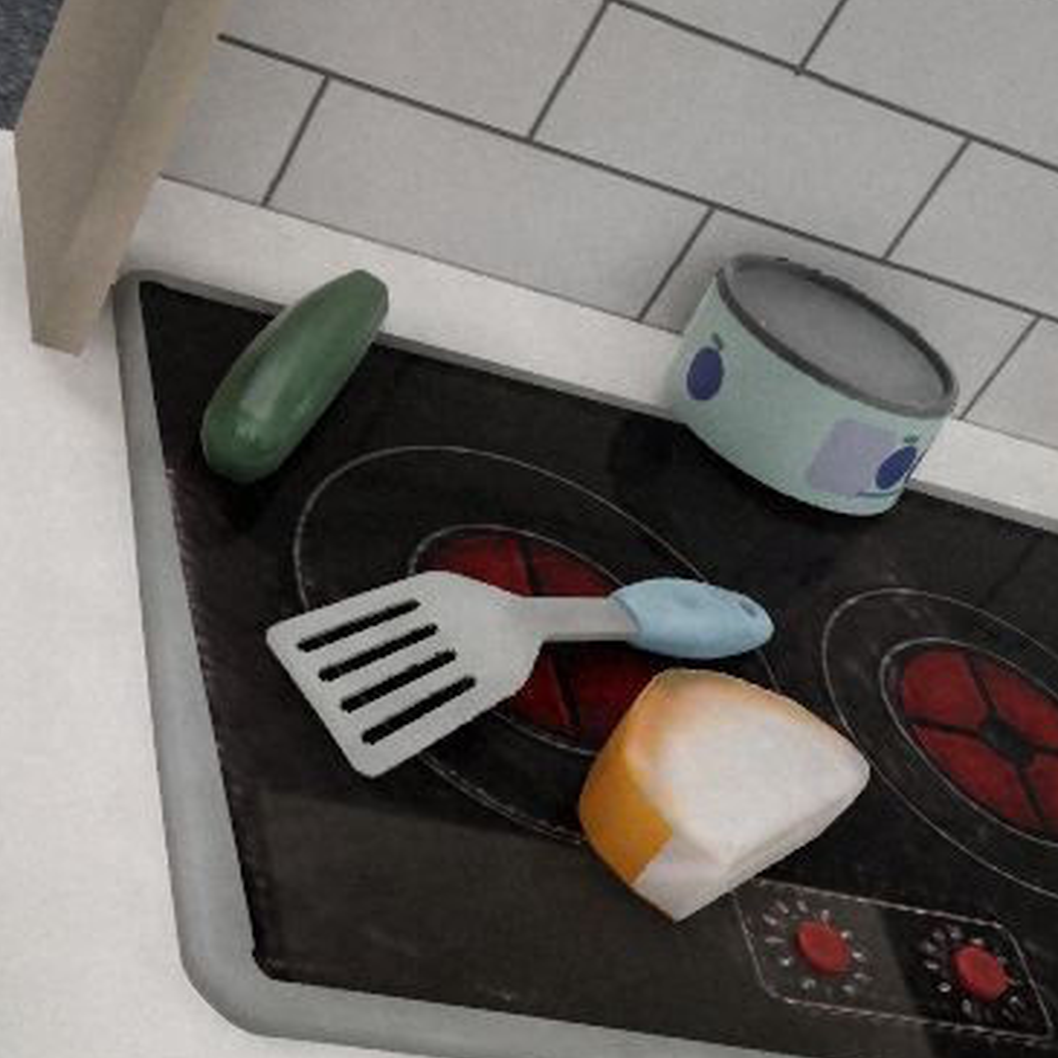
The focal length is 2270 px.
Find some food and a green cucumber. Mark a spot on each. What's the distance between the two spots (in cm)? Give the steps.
Food: pixel (731, 792), depth: about 40.6 cm
Green cucumber: pixel (302, 360), depth: about 43.7 cm
Offset in the image plane: about 11.5 cm
Depth offset = 43.7 - 40.6 = 3.1 cm
Distance = sqrt(offset in the image plane^2 + depth offset^2) = sqrt(11.5^2 + 3.1^2) = 11.9 cm
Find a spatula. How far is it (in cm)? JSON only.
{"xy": [497, 647], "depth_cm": 41.0}
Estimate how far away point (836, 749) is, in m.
0.43
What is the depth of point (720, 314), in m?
0.52
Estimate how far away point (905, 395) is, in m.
0.52
